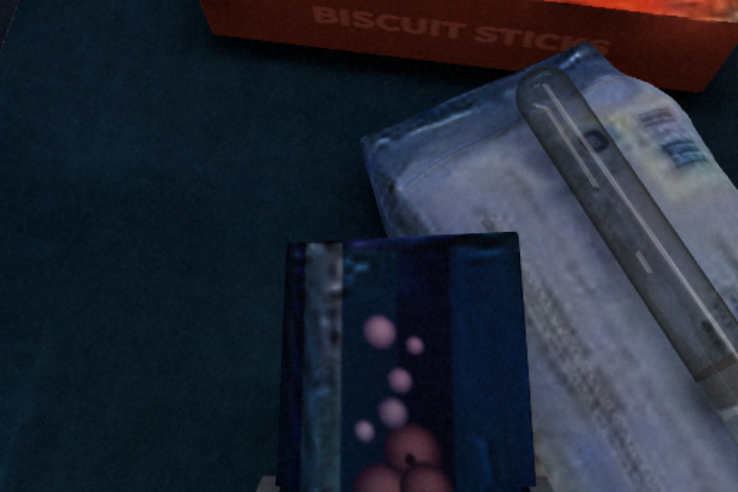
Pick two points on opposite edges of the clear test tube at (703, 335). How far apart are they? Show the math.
Physical span ≈ 2.0 cm
Edges: (677, 353), (734, 316)
Span in the image = √((734 - 677)² + (353 - 316)²) = 68 px
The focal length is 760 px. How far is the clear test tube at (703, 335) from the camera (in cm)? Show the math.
Depth = focal length · physical span / span in the image = 760 · 2.0 / 68 = 22.4 cm
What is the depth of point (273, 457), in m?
0.285
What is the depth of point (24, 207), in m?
0.316
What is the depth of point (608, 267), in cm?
24.9
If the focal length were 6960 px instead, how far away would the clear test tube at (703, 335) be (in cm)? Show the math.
Depth = focal length · physical span / span in the image = 6960 · 2.0 / 68 = 204.7 cm
